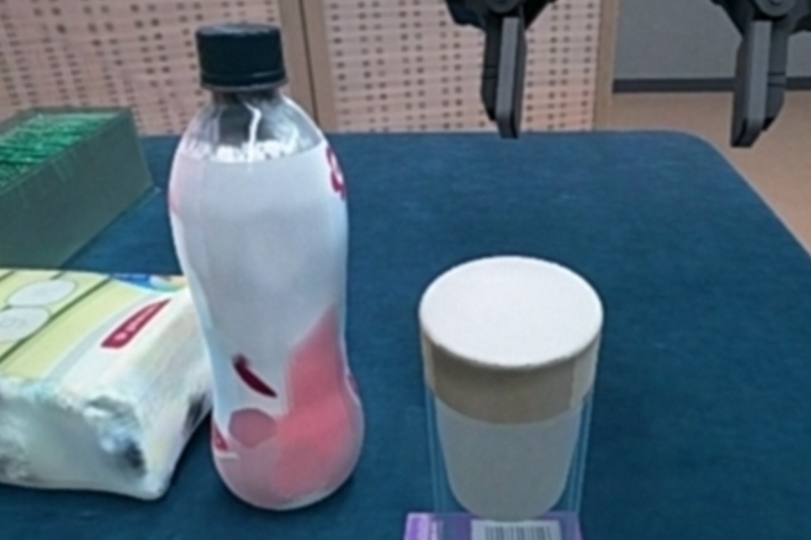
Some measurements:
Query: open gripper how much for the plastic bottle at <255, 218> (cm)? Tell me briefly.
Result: The width of the plastic bottle at <255, 218> is 6.0 cm.
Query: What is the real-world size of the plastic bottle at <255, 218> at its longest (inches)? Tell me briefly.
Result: Physically, the plastic bottle at <255, 218> is about 7.1 in in length.
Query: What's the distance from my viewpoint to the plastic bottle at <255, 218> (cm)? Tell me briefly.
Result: The plastic bottle at <255, 218> sits 25.8 cm from the camera.
